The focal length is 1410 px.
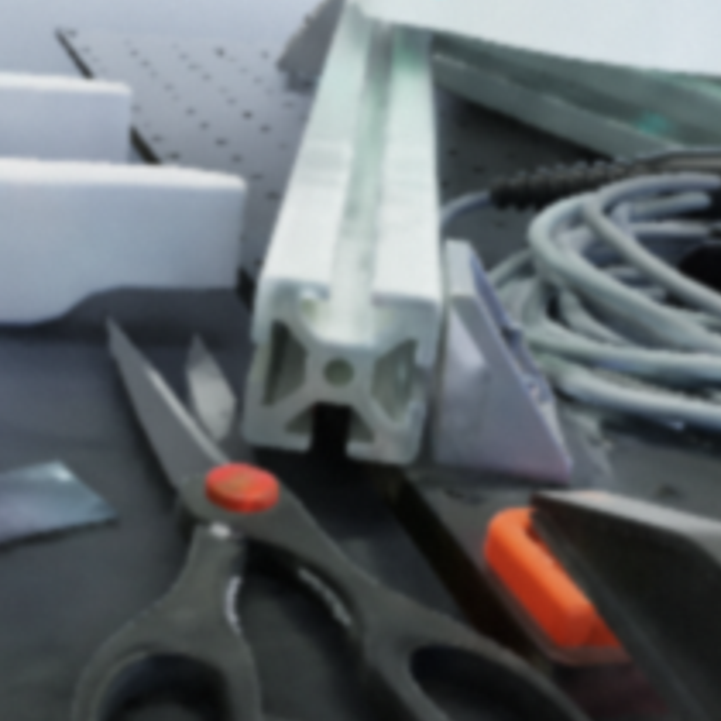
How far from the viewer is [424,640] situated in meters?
0.252

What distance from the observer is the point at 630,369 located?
1.166ft

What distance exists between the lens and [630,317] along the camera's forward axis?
0.378 meters

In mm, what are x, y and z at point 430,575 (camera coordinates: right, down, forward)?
(15, 45, 293)

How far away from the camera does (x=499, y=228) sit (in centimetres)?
51.2

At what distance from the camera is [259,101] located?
2.168 feet

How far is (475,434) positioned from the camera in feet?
1.023

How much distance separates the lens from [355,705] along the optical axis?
9.67 inches

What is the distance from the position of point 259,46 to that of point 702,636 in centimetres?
62.0

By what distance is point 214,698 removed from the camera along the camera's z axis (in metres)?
0.235

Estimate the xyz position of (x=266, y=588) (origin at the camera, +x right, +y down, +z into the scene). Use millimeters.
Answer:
(-19, 45, 277)

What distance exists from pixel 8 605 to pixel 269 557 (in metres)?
0.053

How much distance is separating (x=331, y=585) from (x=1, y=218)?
0.506ft

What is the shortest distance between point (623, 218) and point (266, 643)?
20.5 centimetres
